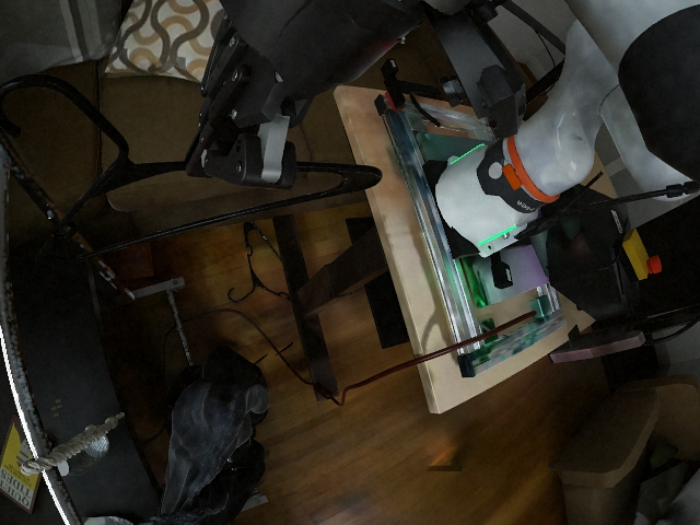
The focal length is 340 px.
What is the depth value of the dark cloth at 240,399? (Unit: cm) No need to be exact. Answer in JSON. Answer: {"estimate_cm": 37}
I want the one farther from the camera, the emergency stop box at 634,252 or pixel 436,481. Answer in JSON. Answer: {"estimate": "pixel 436,481"}
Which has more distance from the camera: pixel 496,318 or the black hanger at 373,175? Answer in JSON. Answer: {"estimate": "pixel 496,318"}
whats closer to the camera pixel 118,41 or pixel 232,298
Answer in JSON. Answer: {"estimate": "pixel 118,41"}
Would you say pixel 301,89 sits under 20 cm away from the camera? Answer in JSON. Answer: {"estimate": true}
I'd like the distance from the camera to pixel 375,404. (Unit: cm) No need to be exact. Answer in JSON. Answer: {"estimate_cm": 120}
